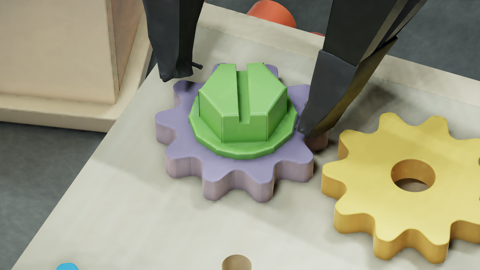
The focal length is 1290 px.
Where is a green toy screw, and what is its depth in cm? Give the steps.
Location: (250, 128)
Edges: (190, 112), (295, 109)
Apparent size = √((295 − 190)² + (112 − 109)²) = 105 px
True size ≈ 3.3 cm
Depth = focal length × true size ÷ apparent size = 1290 × 3.3 ÷ 105 = 40.5 cm
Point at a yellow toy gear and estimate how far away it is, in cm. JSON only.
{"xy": [379, 169], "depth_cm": 39.0}
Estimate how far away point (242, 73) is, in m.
0.40
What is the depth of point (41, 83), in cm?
58.5
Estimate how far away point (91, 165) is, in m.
0.40
